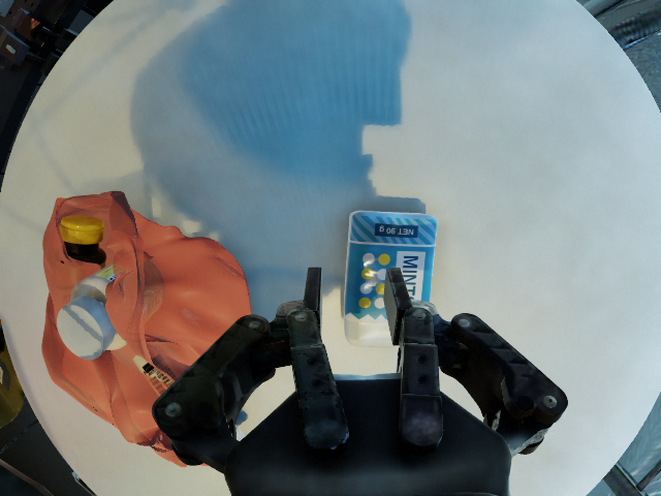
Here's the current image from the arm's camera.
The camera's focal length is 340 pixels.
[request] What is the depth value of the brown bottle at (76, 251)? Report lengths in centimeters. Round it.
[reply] 22 centimeters
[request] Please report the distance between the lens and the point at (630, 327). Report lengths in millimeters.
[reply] 267 millimeters
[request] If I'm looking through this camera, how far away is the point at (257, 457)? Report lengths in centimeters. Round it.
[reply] 8 centimeters
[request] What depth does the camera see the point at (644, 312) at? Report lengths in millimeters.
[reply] 264 millimeters
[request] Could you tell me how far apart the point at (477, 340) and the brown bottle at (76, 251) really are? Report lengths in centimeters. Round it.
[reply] 28 centimeters
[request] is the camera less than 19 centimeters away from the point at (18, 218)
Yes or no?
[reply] no
